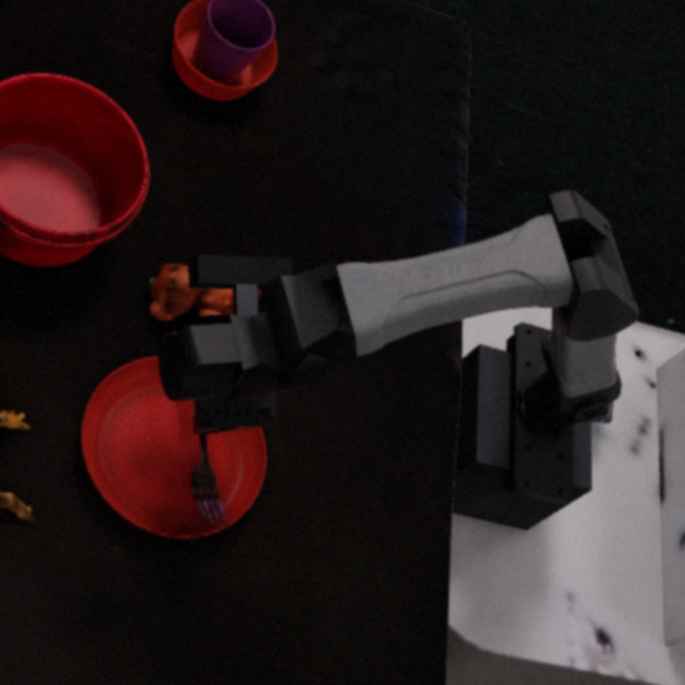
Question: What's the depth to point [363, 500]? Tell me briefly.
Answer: 5.1 feet.

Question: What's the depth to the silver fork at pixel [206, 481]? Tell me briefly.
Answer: 4.8 feet.

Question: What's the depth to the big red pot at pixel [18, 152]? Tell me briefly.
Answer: 5.1 feet.

